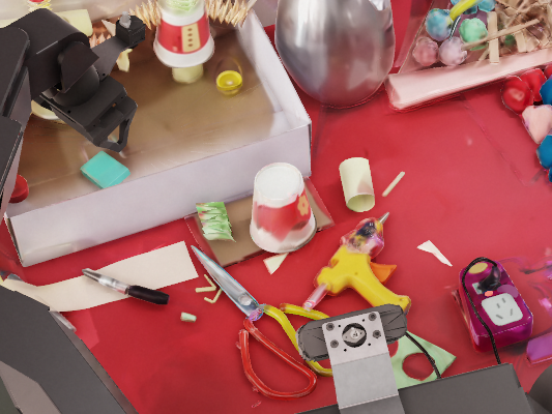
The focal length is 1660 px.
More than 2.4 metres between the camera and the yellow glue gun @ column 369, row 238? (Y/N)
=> N.
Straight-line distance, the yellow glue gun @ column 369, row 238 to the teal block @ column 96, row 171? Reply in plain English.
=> The real-world distance between the yellow glue gun @ column 369, row 238 and the teal block @ column 96, row 171 is approximately 0.34 metres.
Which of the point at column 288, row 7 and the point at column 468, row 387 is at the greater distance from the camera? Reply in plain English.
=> From the camera's viewpoint, the farther of the point at column 288, row 7 and the point at column 468, row 387 is the point at column 288, row 7.
